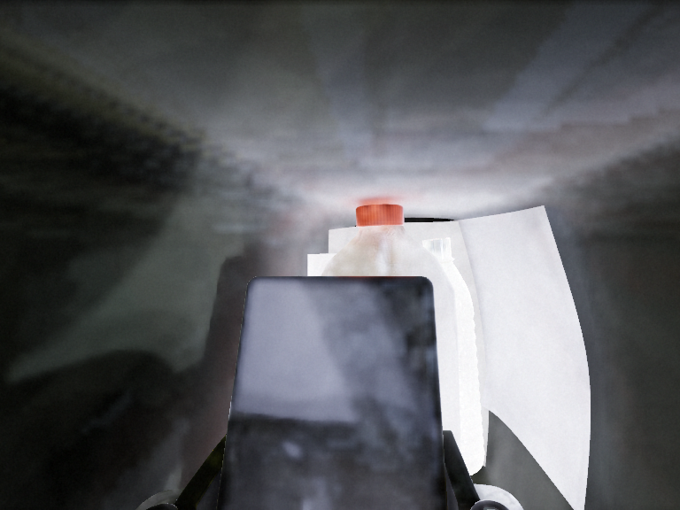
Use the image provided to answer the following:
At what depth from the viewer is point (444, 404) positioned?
0.24m

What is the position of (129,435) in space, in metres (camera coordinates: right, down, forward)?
(-0.071, 0.062, 0.116)

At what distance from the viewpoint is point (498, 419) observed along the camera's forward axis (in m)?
0.35

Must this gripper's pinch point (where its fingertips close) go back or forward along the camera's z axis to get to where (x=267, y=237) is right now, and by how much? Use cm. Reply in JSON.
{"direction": "forward", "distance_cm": 7.5}

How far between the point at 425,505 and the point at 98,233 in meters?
0.13

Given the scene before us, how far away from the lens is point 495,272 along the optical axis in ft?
0.96

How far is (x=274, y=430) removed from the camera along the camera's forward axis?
4.25 inches

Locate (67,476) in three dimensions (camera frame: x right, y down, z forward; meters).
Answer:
(-0.076, 0.063, 0.097)

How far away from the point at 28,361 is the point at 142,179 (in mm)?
57

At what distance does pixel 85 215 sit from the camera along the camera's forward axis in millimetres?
99

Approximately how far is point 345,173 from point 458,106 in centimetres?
8.2

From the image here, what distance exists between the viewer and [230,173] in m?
0.14

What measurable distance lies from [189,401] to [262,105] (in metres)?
0.13

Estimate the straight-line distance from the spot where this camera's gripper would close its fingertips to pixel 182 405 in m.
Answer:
0.07

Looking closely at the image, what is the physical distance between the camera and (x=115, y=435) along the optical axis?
0.11m

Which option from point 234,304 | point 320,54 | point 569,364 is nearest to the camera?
point 320,54

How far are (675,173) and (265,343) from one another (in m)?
0.16

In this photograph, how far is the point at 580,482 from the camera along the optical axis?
190 millimetres

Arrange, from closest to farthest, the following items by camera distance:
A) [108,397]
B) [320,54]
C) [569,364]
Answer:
1. [320,54]
2. [108,397]
3. [569,364]

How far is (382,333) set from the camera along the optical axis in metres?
0.11

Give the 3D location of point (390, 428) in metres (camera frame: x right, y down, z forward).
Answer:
(0.018, 0.058, 0.104)

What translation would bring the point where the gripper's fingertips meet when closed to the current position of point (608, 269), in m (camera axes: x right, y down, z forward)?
(0.148, -0.071, 0.024)

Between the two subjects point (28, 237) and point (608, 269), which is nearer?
point (28, 237)

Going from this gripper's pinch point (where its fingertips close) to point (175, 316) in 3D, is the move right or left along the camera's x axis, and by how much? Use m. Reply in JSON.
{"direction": "left", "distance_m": 0.067}

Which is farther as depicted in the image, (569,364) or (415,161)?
(569,364)

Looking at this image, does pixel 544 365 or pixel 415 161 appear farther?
pixel 544 365

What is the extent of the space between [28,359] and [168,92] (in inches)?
2.96
